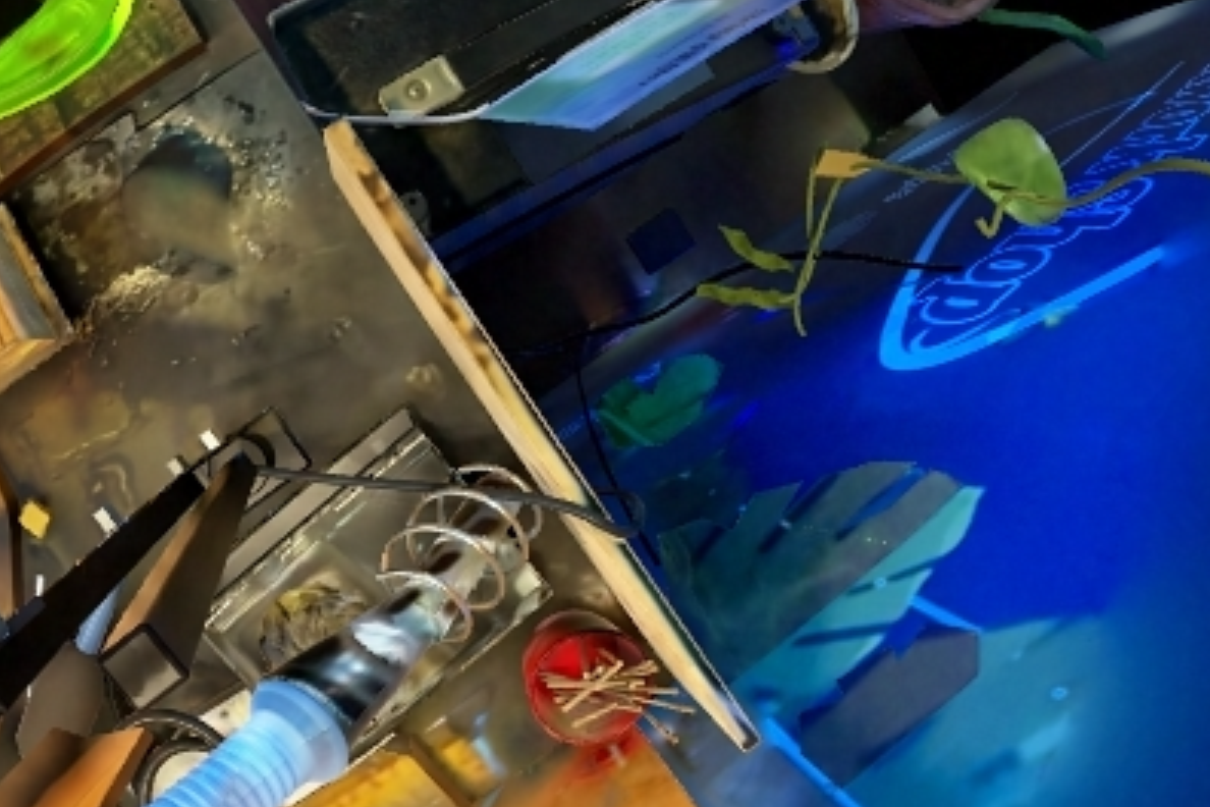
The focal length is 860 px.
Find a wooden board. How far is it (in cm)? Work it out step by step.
Location: (548, 453)
Edge pixels: (325, 128), (575, 504)
Apparent size = √((575 − 325)² + (504 − 128)²) = 452 px
Real size ≈ 14.0 cm
Distance = focal length × real size ÷ apparent size = 860 × 14.0 ÷ 452 = 26.6 cm
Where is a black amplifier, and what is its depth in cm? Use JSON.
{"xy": [441, 22], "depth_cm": 47.3}
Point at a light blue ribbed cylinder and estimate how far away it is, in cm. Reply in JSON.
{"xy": [276, 753], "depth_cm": 19.2}
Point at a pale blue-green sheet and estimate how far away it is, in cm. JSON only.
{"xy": [606, 65], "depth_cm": 42.6}
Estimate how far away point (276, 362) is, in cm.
32.3
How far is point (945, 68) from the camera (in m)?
1.386
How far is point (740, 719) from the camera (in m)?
0.296
